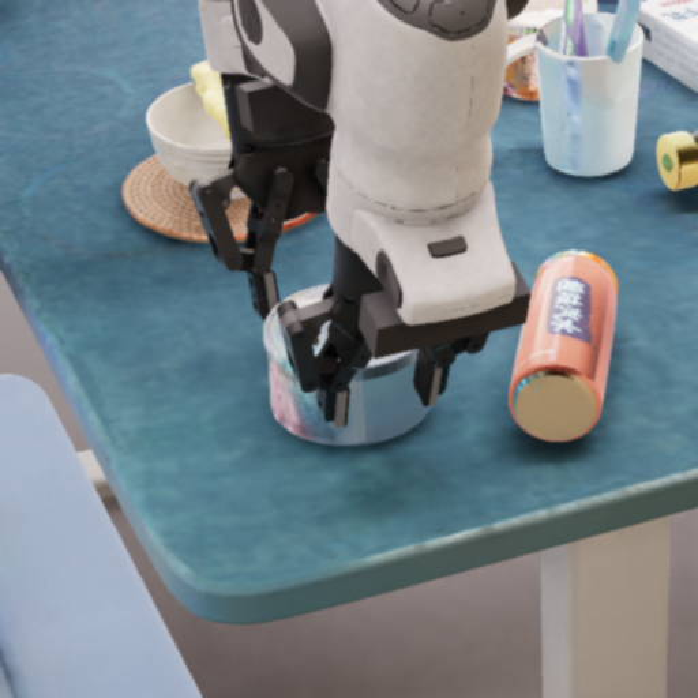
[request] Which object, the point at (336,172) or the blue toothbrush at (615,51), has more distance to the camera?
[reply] the blue toothbrush at (615,51)
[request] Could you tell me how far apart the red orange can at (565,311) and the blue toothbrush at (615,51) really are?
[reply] approximately 28 centimetres
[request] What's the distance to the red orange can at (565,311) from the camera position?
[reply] approximately 159 centimetres
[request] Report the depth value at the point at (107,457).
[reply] approximately 159 centimetres
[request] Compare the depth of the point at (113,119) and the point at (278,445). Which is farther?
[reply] the point at (113,119)
